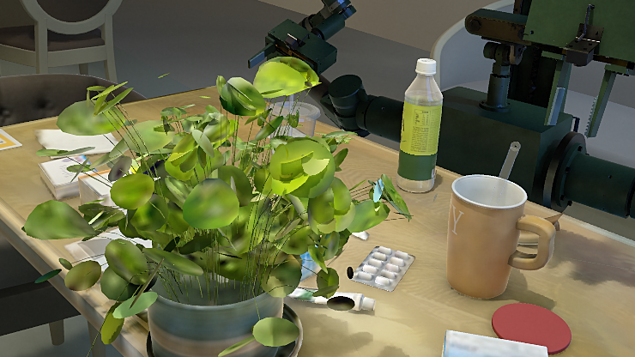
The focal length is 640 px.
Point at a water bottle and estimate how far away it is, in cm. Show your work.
Pixel: (420, 116)
Opposite edges: (413, 192), (426, 75)
Size in pixels = √((426 − 413)² + (192 − 75)²) = 118 px
Real size ≈ 19.1 cm
Depth = focal length × real size / size in pixels = 640 × 19.1 / 118 = 103.6 cm
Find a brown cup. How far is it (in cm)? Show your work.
Pixel: (486, 266)
Opposite edges: (497, 295), (504, 185)
Size in pixels = √((504 − 497)² + (295 − 185)²) = 110 px
Real size ≈ 13.4 cm
Depth = focal length × real size / size in pixels = 640 × 13.4 / 110 = 78.0 cm
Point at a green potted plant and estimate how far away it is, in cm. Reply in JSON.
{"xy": [232, 290], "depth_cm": 59.2}
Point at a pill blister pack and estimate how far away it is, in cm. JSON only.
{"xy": [377, 274], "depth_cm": 80.1}
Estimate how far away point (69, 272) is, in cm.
57.5
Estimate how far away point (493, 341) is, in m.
0.651
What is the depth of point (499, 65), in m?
1.263
